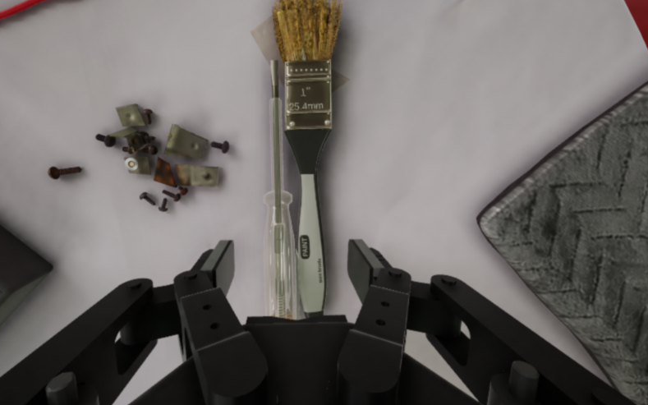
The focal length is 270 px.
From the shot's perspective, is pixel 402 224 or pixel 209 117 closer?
pixel 209 117

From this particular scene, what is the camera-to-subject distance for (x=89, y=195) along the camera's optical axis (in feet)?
0.476

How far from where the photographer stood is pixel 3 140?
0.130 metres

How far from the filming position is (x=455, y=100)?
166 mm

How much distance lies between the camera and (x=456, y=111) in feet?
0.551

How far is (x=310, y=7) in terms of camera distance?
131 millimetres

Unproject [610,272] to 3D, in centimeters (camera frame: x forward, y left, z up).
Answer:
(18.8, -17.1, -4.1)

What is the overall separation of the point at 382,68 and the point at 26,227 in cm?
23.5

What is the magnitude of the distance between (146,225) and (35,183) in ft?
0.222

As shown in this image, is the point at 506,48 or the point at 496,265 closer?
the point at 506,48

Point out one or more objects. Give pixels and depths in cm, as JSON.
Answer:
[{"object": "small metal bracket", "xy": [127, 118], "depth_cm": 13.6}, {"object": "clear screwdriver voltage tester", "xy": [278, 226], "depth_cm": 15.0}, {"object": "paintbrush", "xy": [309, 21], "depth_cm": 13.0}]

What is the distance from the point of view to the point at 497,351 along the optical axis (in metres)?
0.083

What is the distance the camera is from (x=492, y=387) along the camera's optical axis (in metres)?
0.075

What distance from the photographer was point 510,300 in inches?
8.13

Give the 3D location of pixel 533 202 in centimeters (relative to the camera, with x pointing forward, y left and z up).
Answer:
(17.3, -12.0, 0.2)

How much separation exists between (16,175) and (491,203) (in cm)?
29.0

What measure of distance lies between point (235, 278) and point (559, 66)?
0.238 metres

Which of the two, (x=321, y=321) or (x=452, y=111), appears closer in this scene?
(x=321, y=321)
